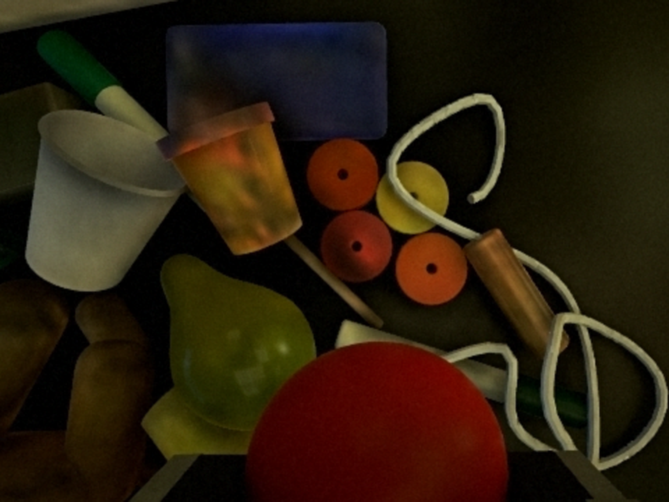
Between the yellow-orange tapered container seen at (237, 149) and the red disc seen at (337, 233), the one that comes first in depth is the yellow-orange tapered container.
Of the white cup seen at (113, 162) and the green toy pear seen at (209, 311), the one in front from the camera's view is the green toy pear.
The camera is separated from the surface at (431, 96) by 208 mm.
The estimated depth of the surface at (255, 46) from the camera is 202 mm.
From the white cup seen at (113, 162) to the yellow-orange tapered container seen at (237, 149) it is 80 mm.
The range from the camera to the surface at (144, 296) is 228 mm.
Of the surface at (442, 452) and the surface at (597, 165), the one nearer the lens is the surface at (442, 452).
The camera sees the surface at (31, 4) at a depth of 201 mm.
